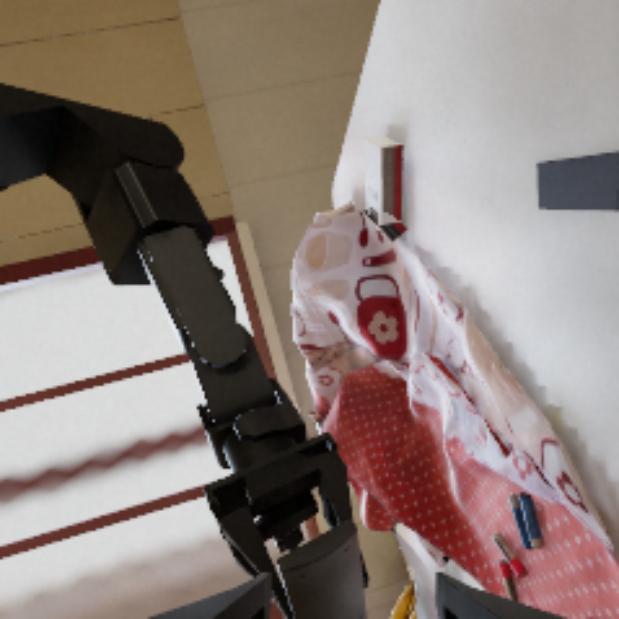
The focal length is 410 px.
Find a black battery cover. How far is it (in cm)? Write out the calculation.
Location: (568, 180)
Edges: (584, 155), (584, 209)
Apparent size = 209 - 155 = 54 px
Physical size ≈ 2.4 cm
Distance = focal length * physical size / apparent size = 410 * 2.4 / 54 = 18.2 cm
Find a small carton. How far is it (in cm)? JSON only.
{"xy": [384, 203], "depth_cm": 42.0}
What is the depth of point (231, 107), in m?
1.19
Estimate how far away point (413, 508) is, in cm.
54.0
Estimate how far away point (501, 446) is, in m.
0.33
